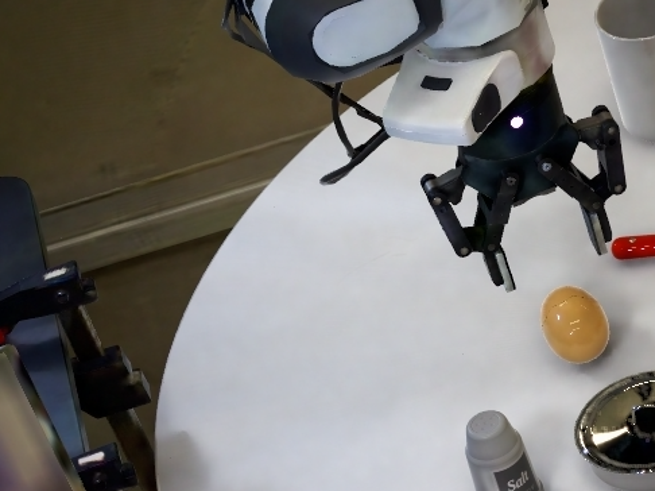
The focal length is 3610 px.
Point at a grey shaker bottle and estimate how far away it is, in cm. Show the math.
Location: (506, 455)
Opposite edges: (470, 472), (529, 458)
Apparent size = sqrt((529 - 470)^2 + (472 - 458)^2) = 61 px
True size ≈ 4.0 cm
Distance = focal length * true size / apparent size = 3610 * 4.0 / 61 = 236.7 cm
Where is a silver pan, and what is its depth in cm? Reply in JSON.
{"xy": [652, 483], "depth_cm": 236.8}
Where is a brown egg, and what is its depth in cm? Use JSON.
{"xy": [553, 297], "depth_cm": 249.0}
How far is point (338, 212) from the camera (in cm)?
269.5
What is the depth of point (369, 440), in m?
2.49
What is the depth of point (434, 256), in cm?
262.6
